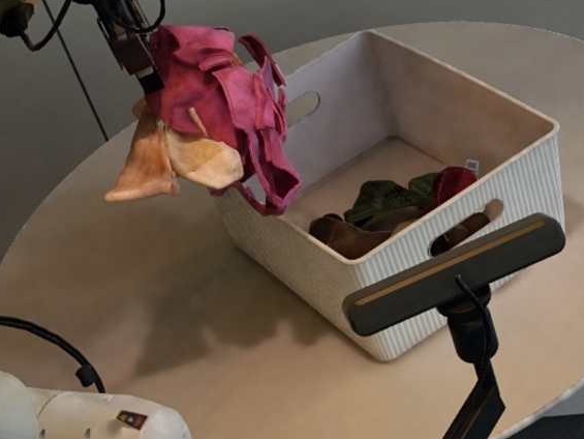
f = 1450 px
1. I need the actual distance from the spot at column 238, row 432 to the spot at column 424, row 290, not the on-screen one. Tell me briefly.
Estimated: 0.52 m.
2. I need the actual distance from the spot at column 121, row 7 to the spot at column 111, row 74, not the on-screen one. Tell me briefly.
Estimated: 1.16 m.
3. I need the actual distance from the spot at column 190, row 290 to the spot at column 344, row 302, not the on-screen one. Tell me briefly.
Estimated: 0.69 m.
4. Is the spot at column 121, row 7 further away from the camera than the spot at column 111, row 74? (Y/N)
N
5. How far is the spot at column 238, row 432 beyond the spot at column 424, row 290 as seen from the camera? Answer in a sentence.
It's 0.46 m farther away.
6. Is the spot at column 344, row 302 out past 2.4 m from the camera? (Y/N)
N
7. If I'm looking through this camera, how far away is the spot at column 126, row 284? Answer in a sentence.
I'd estimate 1.81 m.
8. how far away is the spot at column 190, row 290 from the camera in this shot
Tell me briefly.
Depth: 1.76 m.
